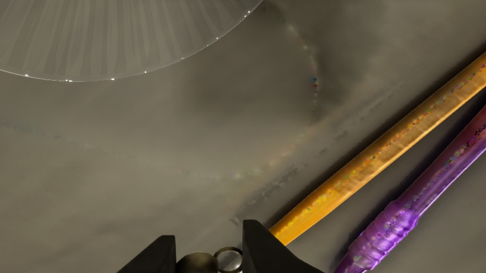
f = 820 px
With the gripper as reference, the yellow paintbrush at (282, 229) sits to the right.
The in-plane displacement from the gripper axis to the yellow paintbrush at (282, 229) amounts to 2 centimetres right and 5 centimetres down.
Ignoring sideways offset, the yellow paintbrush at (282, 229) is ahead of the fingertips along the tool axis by 8 centimetres.
